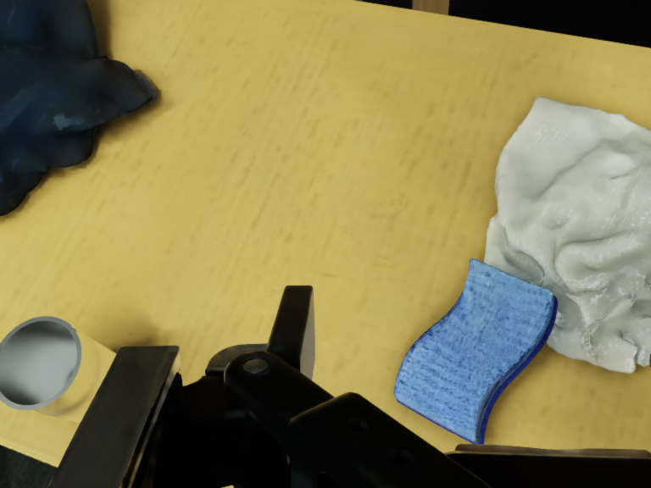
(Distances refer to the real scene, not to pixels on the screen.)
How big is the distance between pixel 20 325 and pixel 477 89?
0.39m

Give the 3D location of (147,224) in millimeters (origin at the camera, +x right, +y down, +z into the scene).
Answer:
(-145, -16, 503)

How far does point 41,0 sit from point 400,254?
38.7cm

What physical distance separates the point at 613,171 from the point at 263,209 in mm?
261

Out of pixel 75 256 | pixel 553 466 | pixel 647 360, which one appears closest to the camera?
pixel 553 466

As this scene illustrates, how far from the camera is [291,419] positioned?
0.318 feet

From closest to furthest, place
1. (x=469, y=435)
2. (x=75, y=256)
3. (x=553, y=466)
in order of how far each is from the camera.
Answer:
(x=553, y=466) → (x=469, y=435) → (x=75, y=256)

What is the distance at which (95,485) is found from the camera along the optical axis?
81 millimetres

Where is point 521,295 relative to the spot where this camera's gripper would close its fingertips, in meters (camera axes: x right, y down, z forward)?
(0.089, 0.018, 0.237)

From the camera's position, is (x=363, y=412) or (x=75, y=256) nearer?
(x=363, y=412)

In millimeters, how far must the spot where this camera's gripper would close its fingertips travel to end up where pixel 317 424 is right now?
90

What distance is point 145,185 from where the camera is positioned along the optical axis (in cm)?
51.9

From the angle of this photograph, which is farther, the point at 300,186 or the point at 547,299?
the point at 300,186

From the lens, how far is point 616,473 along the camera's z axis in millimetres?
90

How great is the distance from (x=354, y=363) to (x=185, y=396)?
0.33m

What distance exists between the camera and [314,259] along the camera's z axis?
1.548 ft

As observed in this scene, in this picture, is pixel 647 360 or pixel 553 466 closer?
pixel 553 466

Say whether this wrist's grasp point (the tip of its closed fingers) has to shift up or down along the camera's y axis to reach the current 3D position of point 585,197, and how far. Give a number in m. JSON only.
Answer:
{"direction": "up", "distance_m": 0.048}

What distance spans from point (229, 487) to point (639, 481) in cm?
36.5

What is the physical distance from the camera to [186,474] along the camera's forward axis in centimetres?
11.2

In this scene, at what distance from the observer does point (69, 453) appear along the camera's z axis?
0.09 meters

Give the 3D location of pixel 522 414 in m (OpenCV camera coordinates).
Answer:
(0.130, 0.113, 0.408)

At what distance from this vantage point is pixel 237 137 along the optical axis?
1.728ft

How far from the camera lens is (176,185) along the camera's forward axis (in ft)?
1.69

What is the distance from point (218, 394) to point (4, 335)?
16.96 inches

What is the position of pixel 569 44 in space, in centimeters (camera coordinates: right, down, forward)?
(20.7, -16.9, 52.3)

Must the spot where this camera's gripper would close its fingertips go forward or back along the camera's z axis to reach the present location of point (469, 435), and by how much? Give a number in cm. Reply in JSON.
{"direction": "forward", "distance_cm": 21.0}
